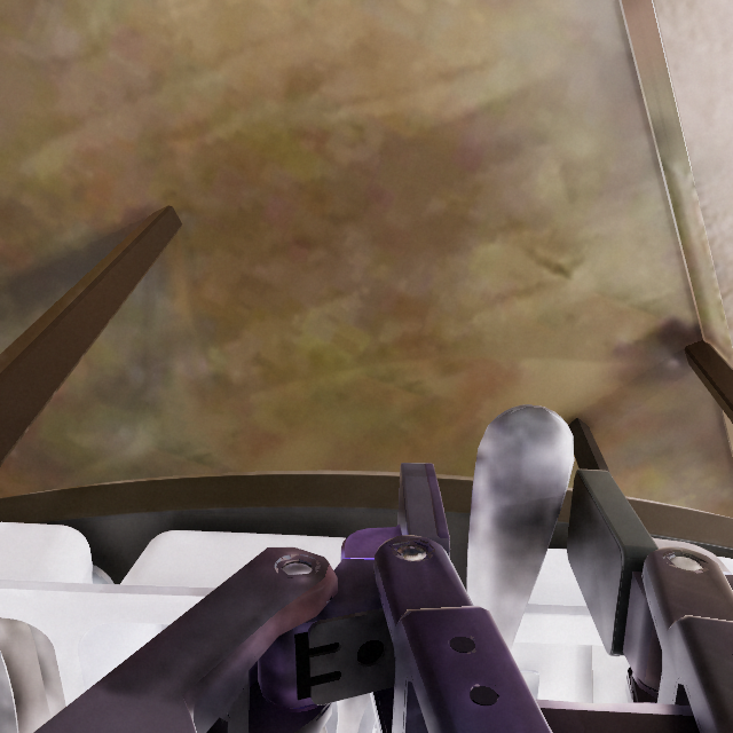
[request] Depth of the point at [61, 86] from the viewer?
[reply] 86.7 cm
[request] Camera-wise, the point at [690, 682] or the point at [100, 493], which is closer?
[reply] the point at [690, 682]
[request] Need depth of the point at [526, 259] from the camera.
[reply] 94.1 cm
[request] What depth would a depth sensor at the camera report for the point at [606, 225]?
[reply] 92.0 cm
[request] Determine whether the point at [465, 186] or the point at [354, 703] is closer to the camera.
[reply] the point at [354, 703]
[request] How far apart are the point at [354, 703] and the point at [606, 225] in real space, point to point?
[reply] 79.0 cm
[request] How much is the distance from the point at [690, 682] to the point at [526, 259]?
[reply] 87.8 cm
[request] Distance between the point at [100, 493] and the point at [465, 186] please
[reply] 74.4 cm
